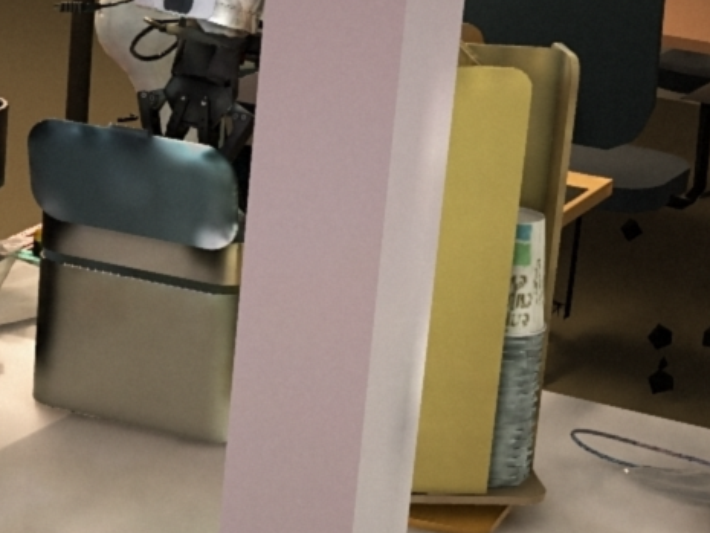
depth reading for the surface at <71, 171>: 2.73m
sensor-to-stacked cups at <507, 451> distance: 2.60m
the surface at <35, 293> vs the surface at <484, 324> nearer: the surface at <484, 324>
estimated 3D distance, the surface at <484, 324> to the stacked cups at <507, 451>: 0.14m
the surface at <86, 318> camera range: 2.78m
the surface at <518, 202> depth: 2.52m
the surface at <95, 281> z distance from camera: 2.77m
